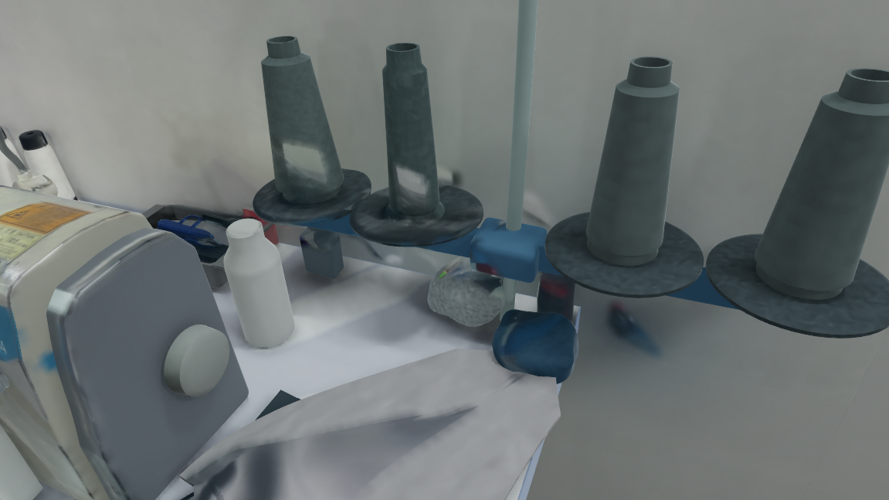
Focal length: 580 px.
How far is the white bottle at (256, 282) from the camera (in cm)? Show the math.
Real size: about 15.0 cm
Edge pixels: (241, 219), (273, 346)
Apparent size = sqrt((273 - 241)^2 + (346 - 219)^2) = 131 px
Depth = focal length * real size / apparent size = 580 * 15.0 / 131 = 66.4 cm
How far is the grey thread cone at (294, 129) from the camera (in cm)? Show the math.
Real size: about 17.8 cm
Edge pixels: (270, 38), (315, 203)
Apparent size = sqrt((315 - 270)^2 + (203 - 38)^2) = 171 px
Depth = focal length * real size / apparent size = 580 * 17.8 / 171 = 60.4 cm
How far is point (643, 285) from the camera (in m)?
0.493
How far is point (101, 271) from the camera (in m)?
0.417
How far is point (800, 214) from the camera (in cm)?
44.0
